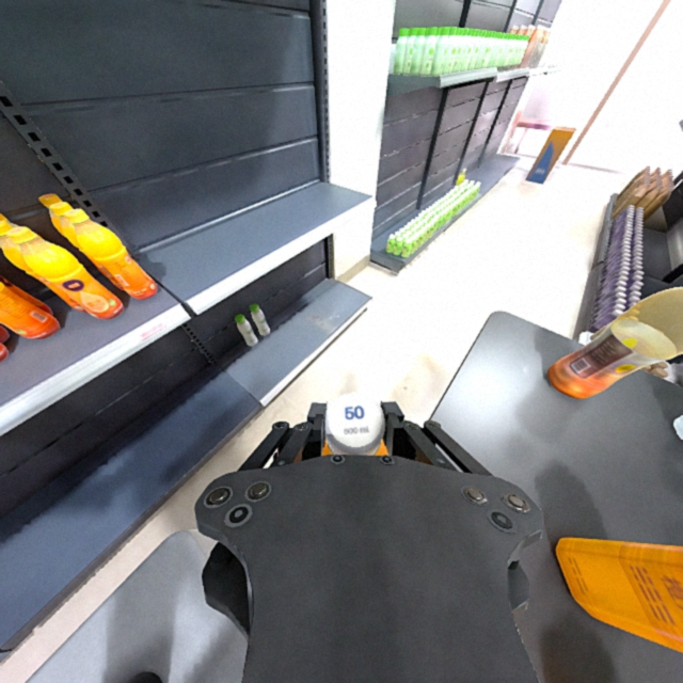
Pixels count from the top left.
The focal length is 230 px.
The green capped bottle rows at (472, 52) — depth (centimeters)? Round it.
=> 117 cm
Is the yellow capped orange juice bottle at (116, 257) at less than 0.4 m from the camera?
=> No
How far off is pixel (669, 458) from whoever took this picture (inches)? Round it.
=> 13 in
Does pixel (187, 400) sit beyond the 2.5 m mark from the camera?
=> No
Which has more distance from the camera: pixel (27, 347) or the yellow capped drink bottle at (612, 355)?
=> Pixel (27, 347)
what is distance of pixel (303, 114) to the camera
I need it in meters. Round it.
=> 0.89 m
